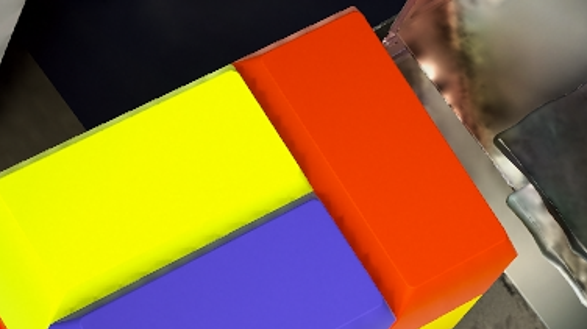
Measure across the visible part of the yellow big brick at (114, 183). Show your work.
True span ≈ 9.5 cm
Endpoints: (83, 132), (164, 266)
Span in pixels = √((164 − 83)² + (266 − 132)²) = 157 px
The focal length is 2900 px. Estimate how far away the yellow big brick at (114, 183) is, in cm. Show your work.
Distance from the camera = focal length × true span ÷ span in pixels = 2900 × 9.5 ÷ 157 = 175.5 cm
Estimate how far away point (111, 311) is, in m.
1.699
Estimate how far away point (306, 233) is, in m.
1.759
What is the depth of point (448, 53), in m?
1.917
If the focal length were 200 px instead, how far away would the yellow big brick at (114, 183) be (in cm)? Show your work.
Distance from the camera = focal length × true span ÷ span in pixels = 200 × 9.5 ÷ 157 = 12.1 cm
